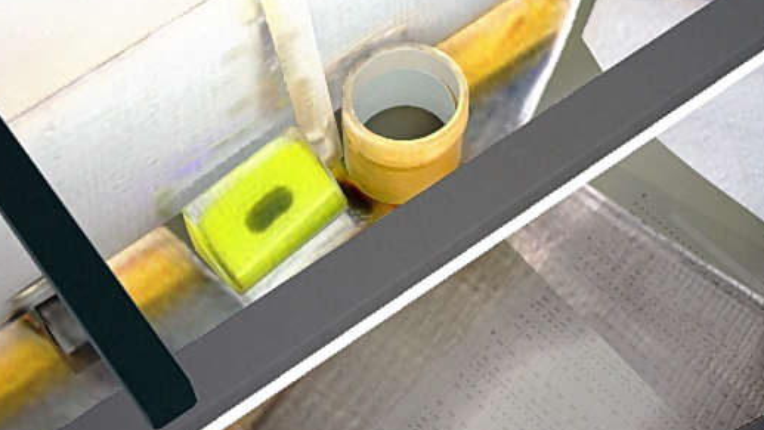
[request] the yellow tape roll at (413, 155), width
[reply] approximately 9 centimeters
